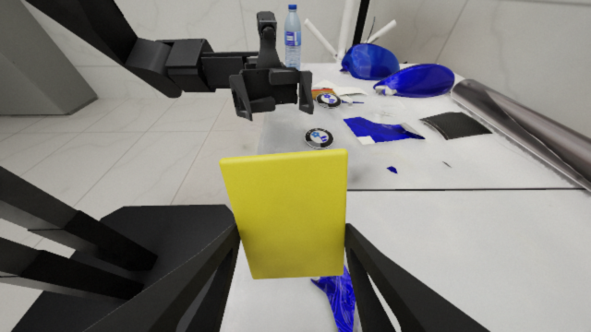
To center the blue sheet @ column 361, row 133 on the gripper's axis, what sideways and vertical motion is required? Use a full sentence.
The alignment correction needed for the blue sheet @ column 361, row 133 in the tool frame is 174 mm to the right and 48 mm down.

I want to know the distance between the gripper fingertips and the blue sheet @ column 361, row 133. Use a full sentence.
From the end effector fingertips to the blue sheet @ column 361, row 133 it is 404 mm.

